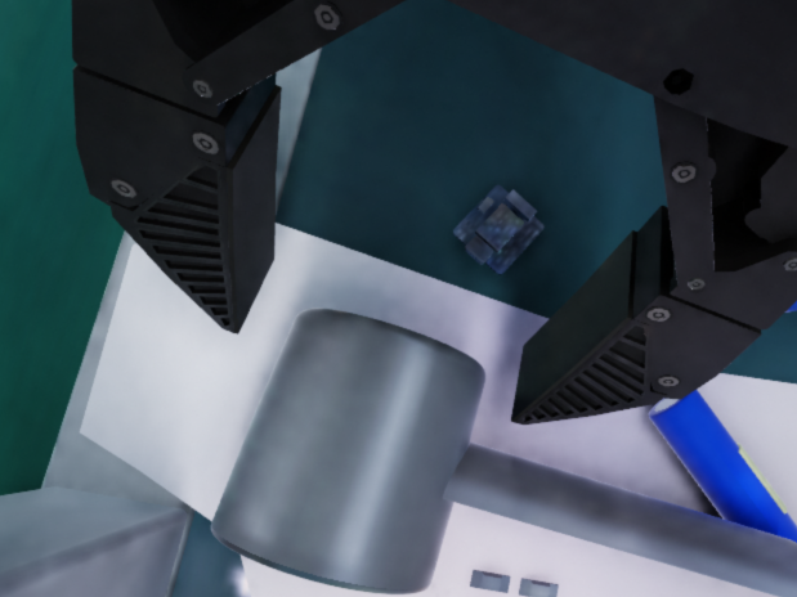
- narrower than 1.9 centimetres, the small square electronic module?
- no
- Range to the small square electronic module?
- about 21.1 centimetres
